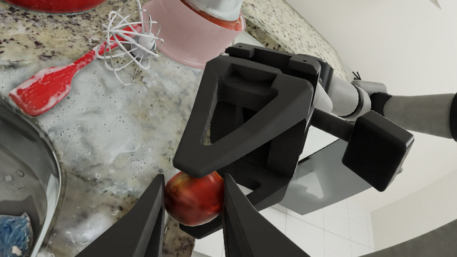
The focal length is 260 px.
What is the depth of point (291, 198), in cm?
144.5
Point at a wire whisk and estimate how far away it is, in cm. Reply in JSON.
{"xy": [144, 42], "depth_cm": 39.2}
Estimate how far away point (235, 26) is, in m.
0.473
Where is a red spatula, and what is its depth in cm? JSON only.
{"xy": [39, 97], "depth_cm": 26.7}
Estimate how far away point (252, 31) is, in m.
0.756
